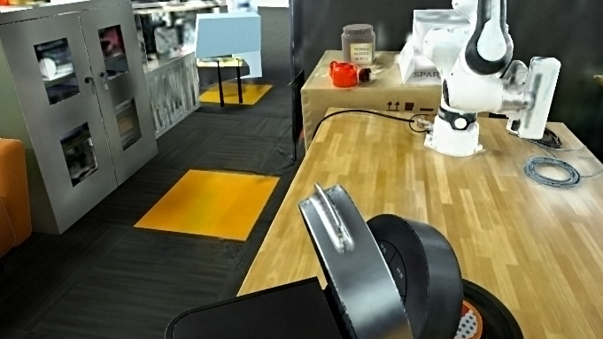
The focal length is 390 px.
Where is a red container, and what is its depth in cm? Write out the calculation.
Location: (341, 75)
Edge pixels: (329, 74), (370, 79)
Apparent size = sqrt((370 - 329)**2 + (79 - 74)**2) = 41 px
Real size ~ 18.2 cm
Distance = focal length * real size / apparent size = 390 * 18.2 / 41 = 173.1 cm
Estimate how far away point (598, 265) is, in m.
0.803
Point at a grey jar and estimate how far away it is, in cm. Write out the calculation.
Location: (359, 46)
Edge pixels: (358, 24), (358, 63)
Apparent size = 63 - 24 = 39 px
Real size ~ 19.9 cm
Distance = focal length * real size / apparent size = 390 * 19.9 / 39 = 199.0 cm
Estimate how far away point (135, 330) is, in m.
1.481
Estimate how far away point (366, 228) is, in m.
0.240
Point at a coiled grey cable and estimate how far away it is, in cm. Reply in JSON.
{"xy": [546, 180], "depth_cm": 108.8}
